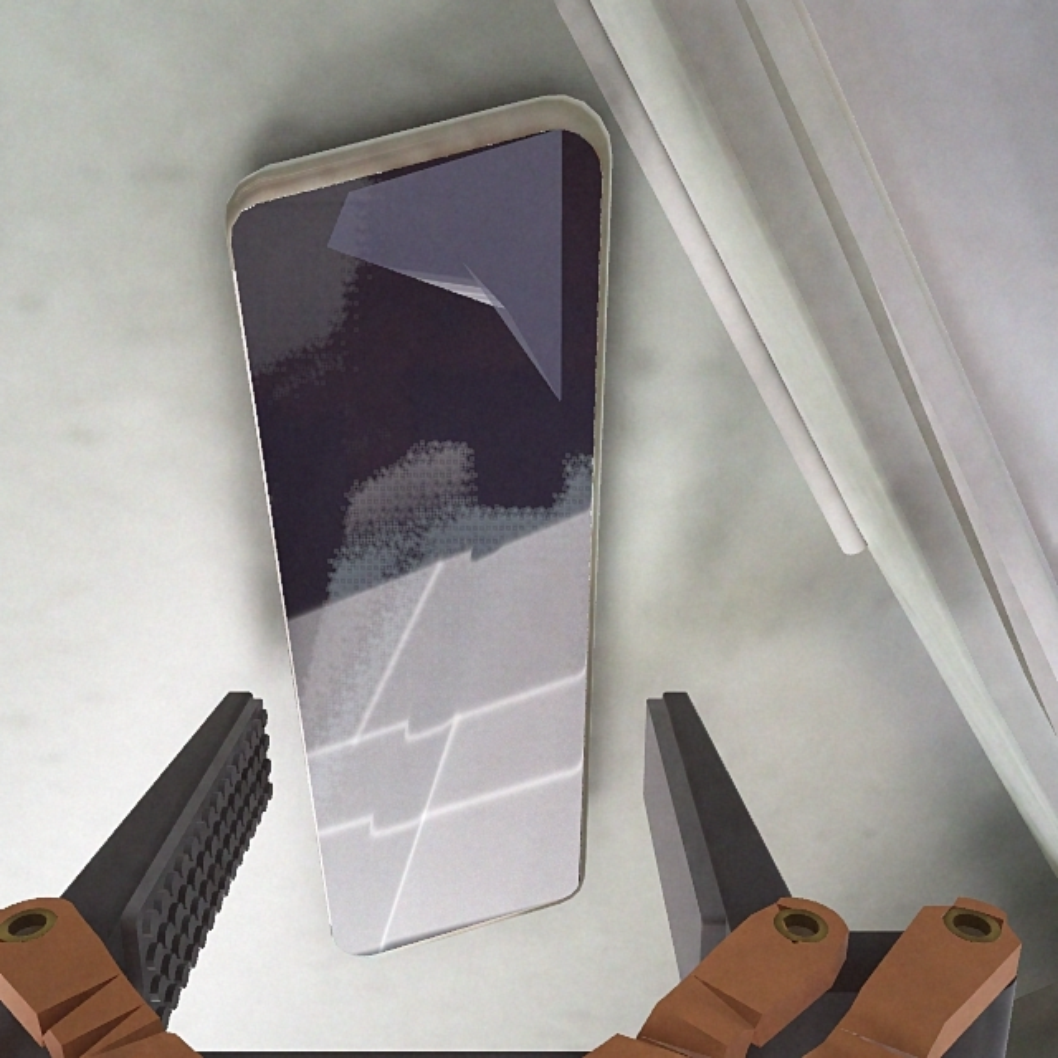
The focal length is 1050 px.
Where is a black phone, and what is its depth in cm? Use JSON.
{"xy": [374, 364], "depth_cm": 15.8}
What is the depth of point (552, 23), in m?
0.147
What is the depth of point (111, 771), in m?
0.209
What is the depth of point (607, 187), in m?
0.145
